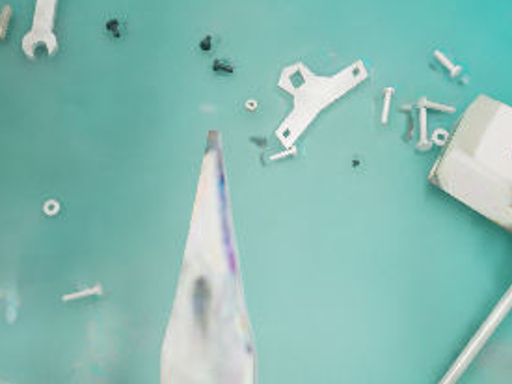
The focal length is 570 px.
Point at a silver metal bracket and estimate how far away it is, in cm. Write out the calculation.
Position in the image: (309, 103)
Endpoints: (288, 67), (325, 107)
Size in the image = √((325 − 288)² + (107 − 67)²) = 54 px
True size ≈ 2.8 cm
Distance = focal length × true size ÷ size in the image = 570 × 2.8 ÷ 54 = 29.6 cm
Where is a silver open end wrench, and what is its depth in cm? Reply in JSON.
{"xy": [30, 43], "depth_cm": 29.0}
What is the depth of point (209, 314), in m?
0.11
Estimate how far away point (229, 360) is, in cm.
10.9
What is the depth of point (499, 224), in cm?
26.1
